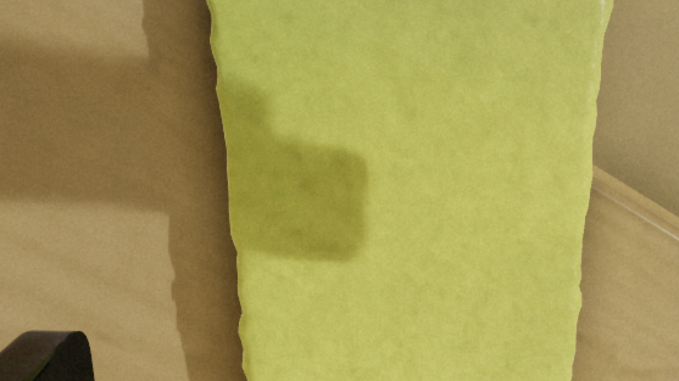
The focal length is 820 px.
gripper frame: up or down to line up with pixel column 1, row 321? To aim directly at pixel column 1, row 321, the end effector must shift, in its own frame, down.
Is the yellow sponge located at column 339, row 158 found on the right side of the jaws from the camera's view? nope
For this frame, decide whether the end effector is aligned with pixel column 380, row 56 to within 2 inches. yep
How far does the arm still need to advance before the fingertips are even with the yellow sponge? In the pointing direction, the distance still to close between the jaws and the yellow sponge is 2.1 inches.
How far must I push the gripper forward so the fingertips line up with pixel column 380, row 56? Along where the gripper points, the separation between its tips and pixel column 380, row 56 is 2.0 inches.
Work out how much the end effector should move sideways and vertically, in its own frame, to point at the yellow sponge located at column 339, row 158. In the gripper's frame, pointing the fingers straight at the yellow sponge located at column 339, row 158 calls for a shift of 0.7 inches left and 0.7 inches up.
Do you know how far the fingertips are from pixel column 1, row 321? From the fingertips, the distance to pixel column 1, row 321 comes to 5.1 inches.
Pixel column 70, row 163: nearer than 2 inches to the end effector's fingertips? nope
